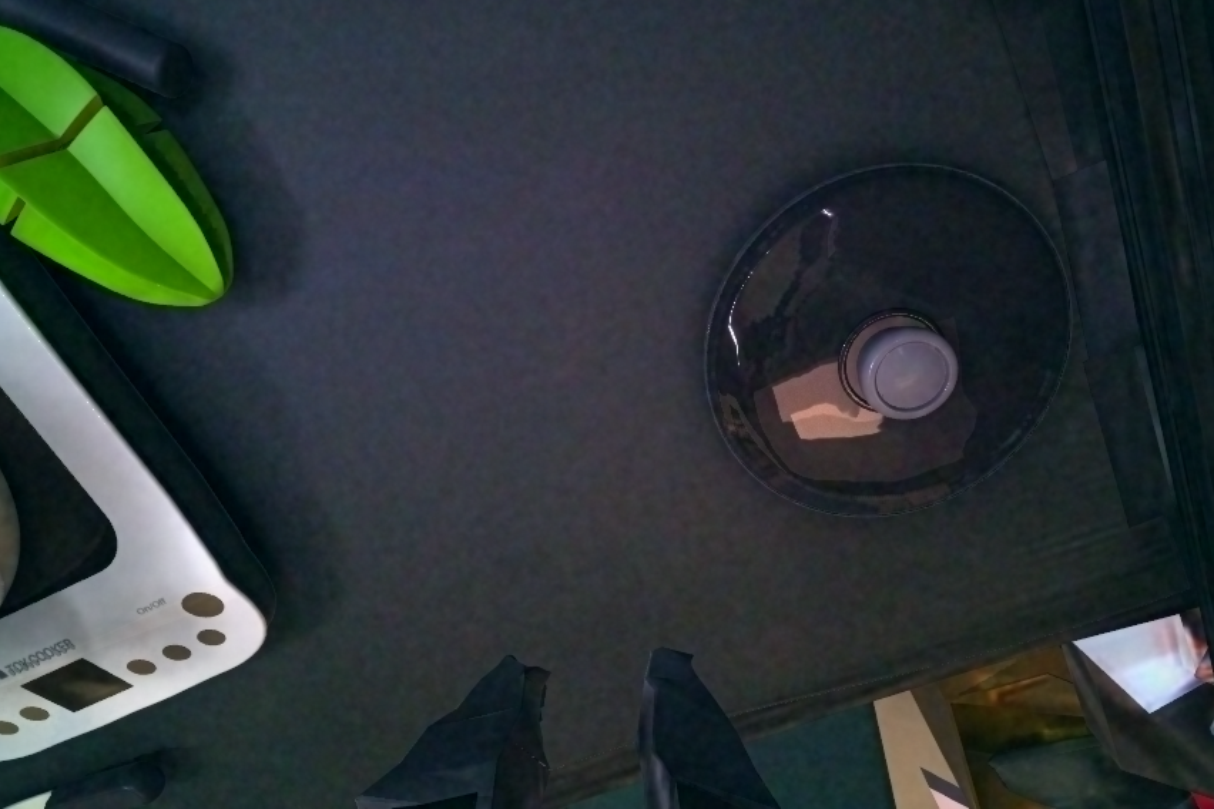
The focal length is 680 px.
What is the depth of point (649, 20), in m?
0.192
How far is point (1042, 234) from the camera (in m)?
0.201
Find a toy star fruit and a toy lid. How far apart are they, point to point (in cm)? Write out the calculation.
Toy star fruit: pixel (110, 202), depth ≈ 17.9 cm
Toy lid: pixel (828, 356), depth ≈ 20.6 cm
Gap in the image plane ≈ 20.1 cm
Depth gap = 20.6 - 17.9 = 2.7 cm
Straight-line distance = sqrt(gap in the image plane^2 + depth gap^2) = sqrt(20.1^2 + 2.7^2) = 20.3 cm
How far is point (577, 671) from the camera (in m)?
0.267
